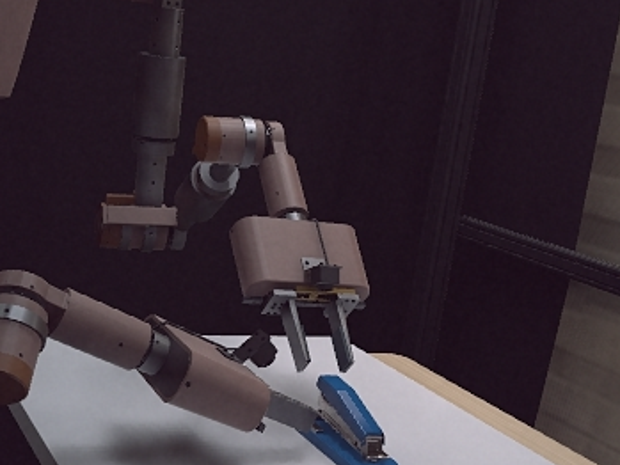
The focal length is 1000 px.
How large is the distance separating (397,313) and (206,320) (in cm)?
58.1

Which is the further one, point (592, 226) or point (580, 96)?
point (592, 226)

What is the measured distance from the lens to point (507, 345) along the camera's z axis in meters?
2.219

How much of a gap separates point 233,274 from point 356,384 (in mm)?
1155

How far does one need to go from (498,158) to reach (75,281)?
99.1 centimetres

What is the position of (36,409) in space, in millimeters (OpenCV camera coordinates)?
(-262, 169, 966)

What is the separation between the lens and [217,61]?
2201 millimetres

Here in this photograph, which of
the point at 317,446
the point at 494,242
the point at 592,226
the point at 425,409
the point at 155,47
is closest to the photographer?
the point at 317,446

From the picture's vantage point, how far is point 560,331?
8.440ft

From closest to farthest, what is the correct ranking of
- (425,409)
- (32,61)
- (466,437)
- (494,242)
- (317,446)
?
(317,446), (466,437), (425,409), (32,61), (494,242)

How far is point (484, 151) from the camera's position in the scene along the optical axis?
236.9cm

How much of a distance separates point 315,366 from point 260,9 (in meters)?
1.175

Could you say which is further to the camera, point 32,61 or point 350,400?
point 32,61

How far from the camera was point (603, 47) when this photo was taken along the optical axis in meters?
2.026

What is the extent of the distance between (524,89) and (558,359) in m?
0.749

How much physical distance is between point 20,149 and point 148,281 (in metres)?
0.402

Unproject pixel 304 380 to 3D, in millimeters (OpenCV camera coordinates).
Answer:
(-6, 176, 1189)

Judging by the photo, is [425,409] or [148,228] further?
[148,228]

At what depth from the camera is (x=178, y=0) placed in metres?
1.381

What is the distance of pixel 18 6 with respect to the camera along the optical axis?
1105 millimetres

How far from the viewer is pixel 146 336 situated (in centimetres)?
85.5

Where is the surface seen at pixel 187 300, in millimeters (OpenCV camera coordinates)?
(-279, 156, 2285)

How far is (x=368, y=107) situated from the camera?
2566mm
